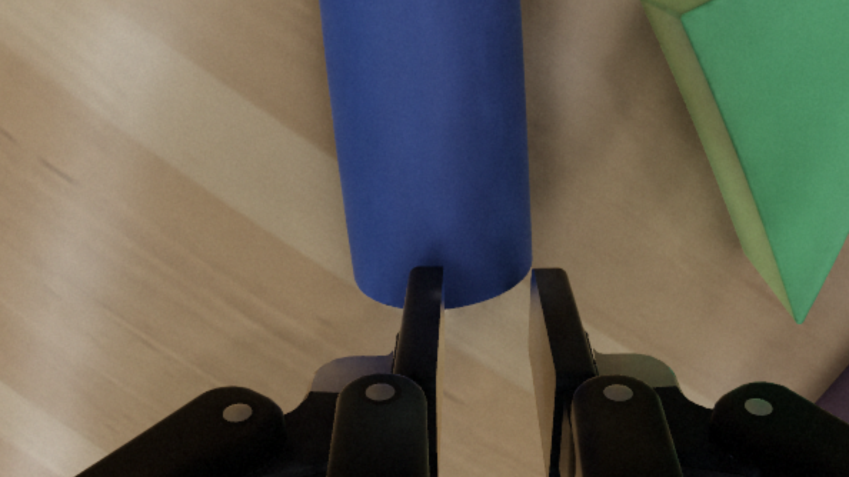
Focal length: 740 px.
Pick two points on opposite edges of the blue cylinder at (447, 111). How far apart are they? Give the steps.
Actual span ≈ 3.7 cm
Endpoints: (333, 120), (525, 105)
Span in the image = √((525 − 333)² + (120 − 105)²) = 193 px
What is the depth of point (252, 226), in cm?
18.0
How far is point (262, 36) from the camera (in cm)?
16.5
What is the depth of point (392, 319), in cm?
18.8
